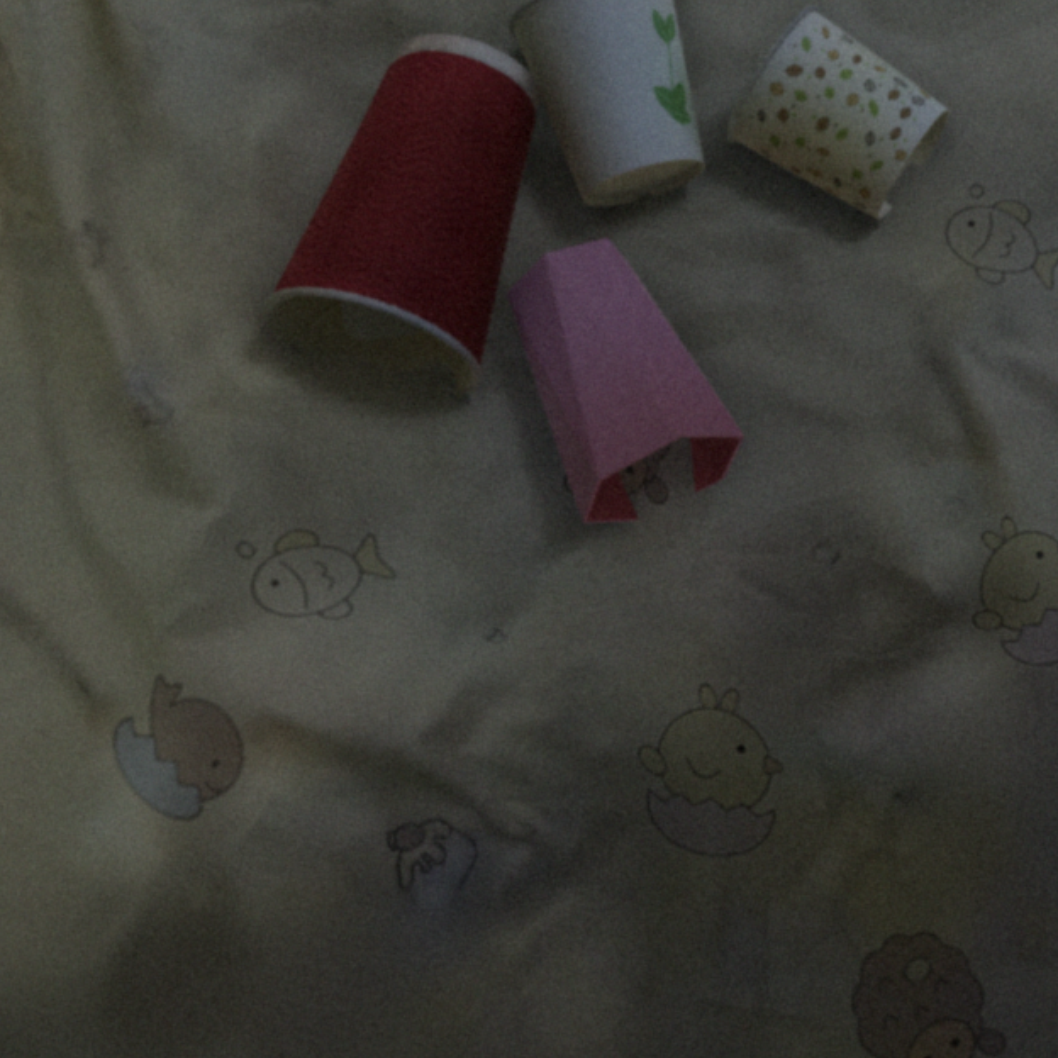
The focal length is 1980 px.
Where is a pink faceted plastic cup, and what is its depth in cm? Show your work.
Position in the image: (612, 390)
Edge pixels: (542, 402), (689, 353)
Size in pixels = √((689 - 542)² + (402 - 353)²) = 155 px
Physical size ≈ 6.1 cm
Distance from the camera = focal length × physical size / size in pixels = 1980 × 6.1 / 155 = 77.9 cm
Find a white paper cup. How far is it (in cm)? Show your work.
Position in the image: (621, 151)
Edge pixels: (544, 104), (684, 67)
Size in pixels = √((684 - 544)² + (104 - 67)²) = 145 px
Physical size ≈ 6.0 cm
Distance from the camera = focal length × physical size / size in pixels = 1980 × 6.0 / 145 = 81.9 cm
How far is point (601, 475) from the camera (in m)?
0.740
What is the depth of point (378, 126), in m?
0.788
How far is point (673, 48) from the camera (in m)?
0.816
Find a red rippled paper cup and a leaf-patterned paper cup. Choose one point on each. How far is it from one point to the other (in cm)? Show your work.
Red rippled paper cup: at (433, 222), depth ≈ 76.4 cm
Leaf-patterned paper cup: at (823, 97), depth ≈ 80.0 cm
Gap in the image plane ≈ 16.1 cm
Depth gap = 80.0 - 76.4 = 3.6 cm
Total distance = √(gap in the image plane² + depth gap²) = √(16.1² + 3.6²) = 16.5 cm
